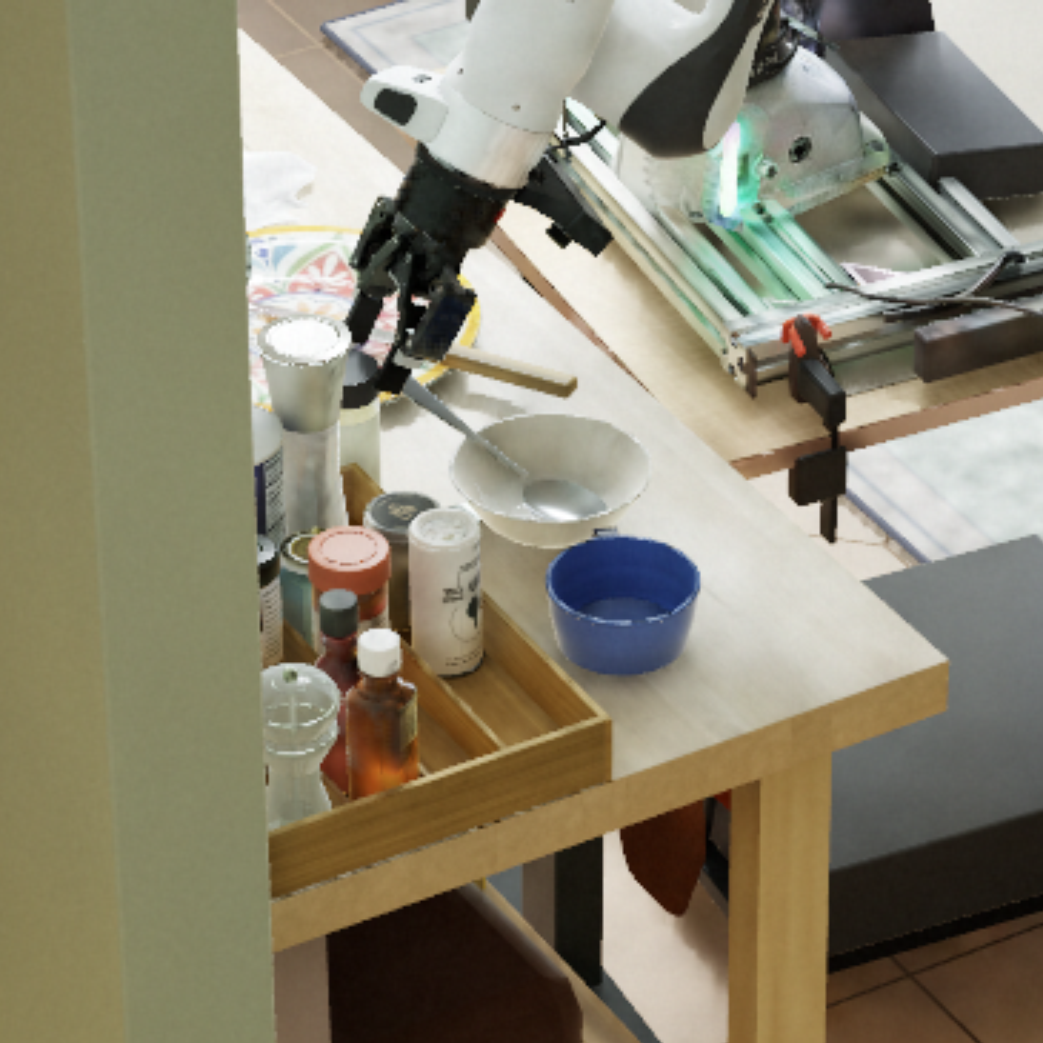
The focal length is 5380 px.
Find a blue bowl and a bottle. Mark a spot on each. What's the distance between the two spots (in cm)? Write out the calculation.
Blue bowl: at (650, 595), depth ~ 379.1 cm
Bottle: at (367, 718), depth ~ 351.4 cm
Offset in the image plane ~ 20.8 cm
Depth offset = 379.1 - 351.4 = 27.7 cm
Straight-line distance = sqrt(offset in the image plane**2 + depth offset**2) = sqrt(20.8**2 + 27.7**2) = 34.6 cm
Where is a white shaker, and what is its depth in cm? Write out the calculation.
Location: (447, 615)
Edge pixels: (442, 508), (449, 680)
Size in pixels = sqrt((449 - 442)**2 + (680 - 508)**2) = 172 px
True size ~ 12.0 cm
Distance = focal length * true size / size in pixels = 5380 * 12.0 / 172 = 375.3 cm
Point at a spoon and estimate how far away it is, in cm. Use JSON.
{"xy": [552, 498], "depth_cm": 386.8}
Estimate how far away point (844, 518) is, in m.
5.538
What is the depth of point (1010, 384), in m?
4.136
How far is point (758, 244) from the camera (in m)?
4.225
